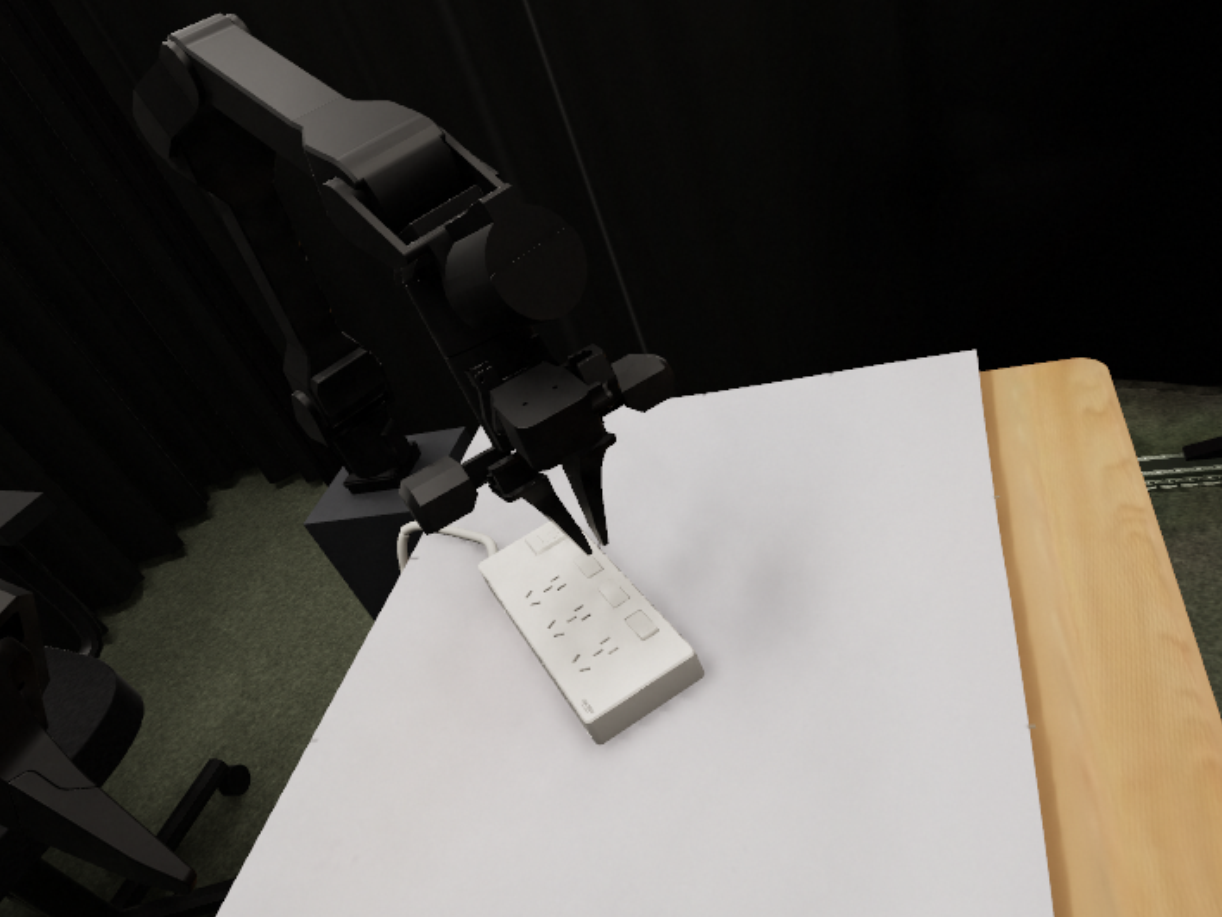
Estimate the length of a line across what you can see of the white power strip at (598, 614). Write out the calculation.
Physical size ≈ 8.8 cm
Edge pixels: (536, 657), (637, 588)
Size in the image = √((637 − 536)² + (657 − 588)²) = 122 px
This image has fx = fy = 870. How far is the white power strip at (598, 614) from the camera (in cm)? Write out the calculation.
Depth = focal length × physical size ÷ size in the image = 870 × 8.8 ÷ 122 = 62.8 cm
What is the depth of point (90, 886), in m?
1.54
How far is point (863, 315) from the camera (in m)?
1.80
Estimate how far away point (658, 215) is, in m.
1.72
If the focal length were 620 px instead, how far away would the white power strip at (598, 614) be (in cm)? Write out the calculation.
Depth = focal length × physical size ÷ size in the image = 620 × 8.8 ÷ 122 = 44.7 cm
